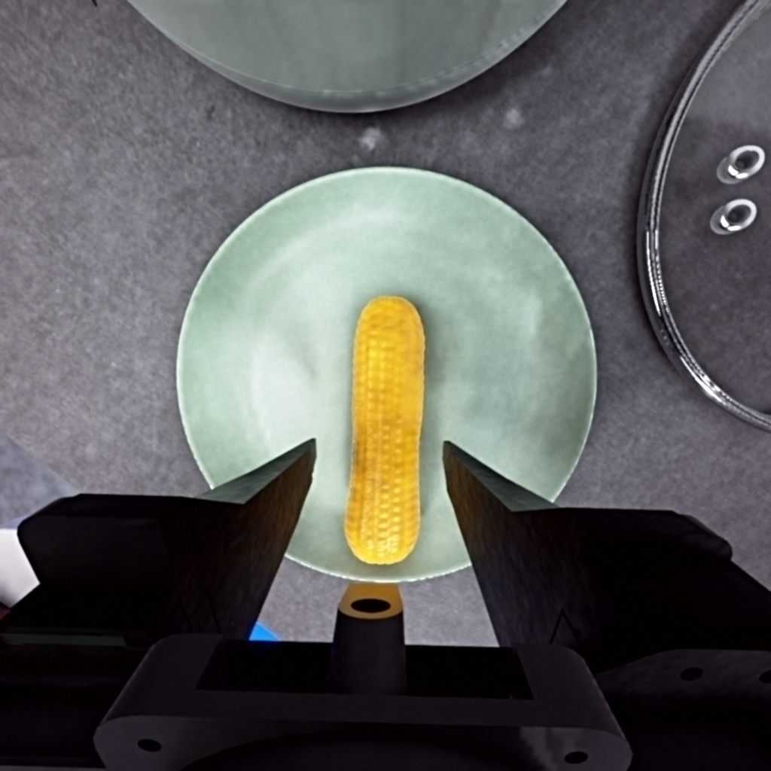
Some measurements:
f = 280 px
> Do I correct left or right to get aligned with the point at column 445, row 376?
right
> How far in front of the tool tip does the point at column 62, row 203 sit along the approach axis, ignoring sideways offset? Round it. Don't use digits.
two inches
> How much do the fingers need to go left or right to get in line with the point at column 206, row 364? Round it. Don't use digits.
left four inches
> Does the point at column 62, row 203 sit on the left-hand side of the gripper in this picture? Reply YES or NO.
YES
